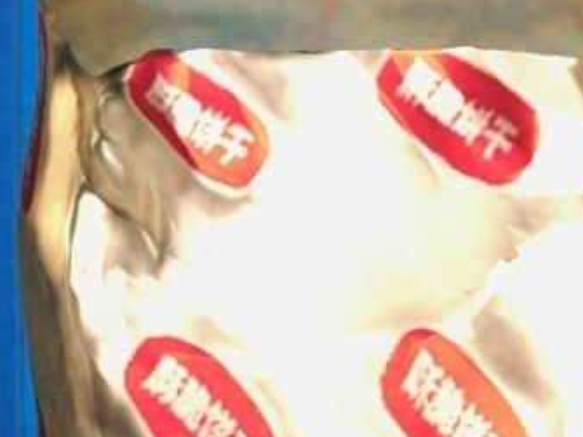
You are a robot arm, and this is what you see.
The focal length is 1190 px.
### Say the depth of the point at column 406, row 357.
a. 14 centimetres
b. 7 centimetres
a

### How far from the camera would you say the gold snack bag at column 235, row 171 is?
a. 13 centimetres
b. 23 centimetres
c. 41 centimetres
d. 73 centimetres
a

### Find the distance between the point at column 30, row 86 and the camera.
a. 27 centimetres
b. 18 centimetres
b

